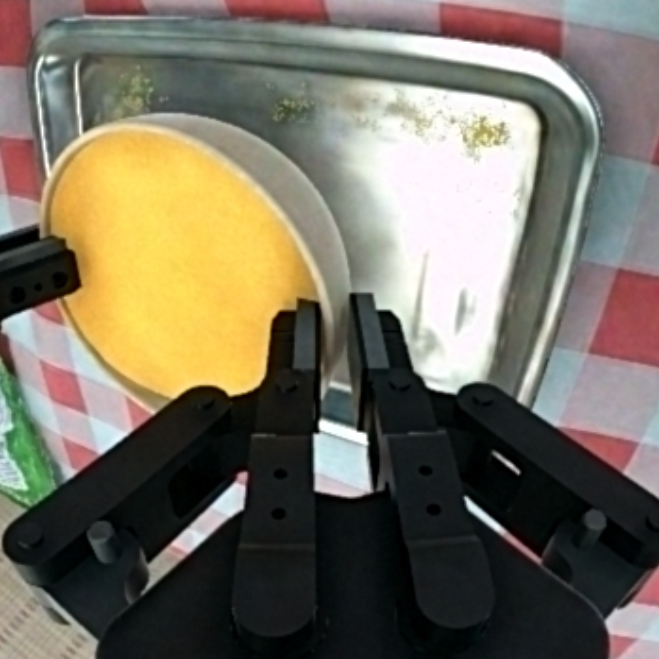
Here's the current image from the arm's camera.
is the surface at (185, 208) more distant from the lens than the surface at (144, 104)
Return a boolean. false
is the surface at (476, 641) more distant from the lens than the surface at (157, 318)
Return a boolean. false
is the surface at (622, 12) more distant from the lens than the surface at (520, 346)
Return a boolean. false
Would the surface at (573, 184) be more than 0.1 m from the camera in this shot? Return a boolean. true
